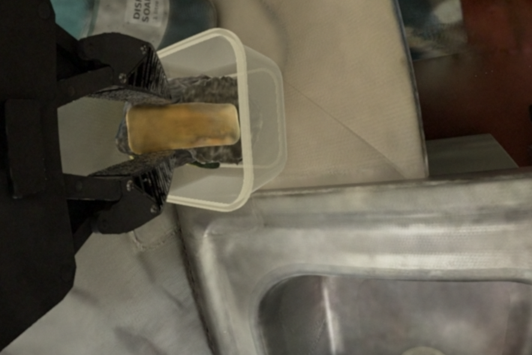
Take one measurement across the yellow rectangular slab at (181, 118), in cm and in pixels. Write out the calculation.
Physical size ~ 2.9 cm
Endpoints: (180, 103), (185, 148)
Size in the image = sqrt((185 - 180)**2 + (148 - 103)**2) = 45 px
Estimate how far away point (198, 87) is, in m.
0.239
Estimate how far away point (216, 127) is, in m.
0.207
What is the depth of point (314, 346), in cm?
40.3
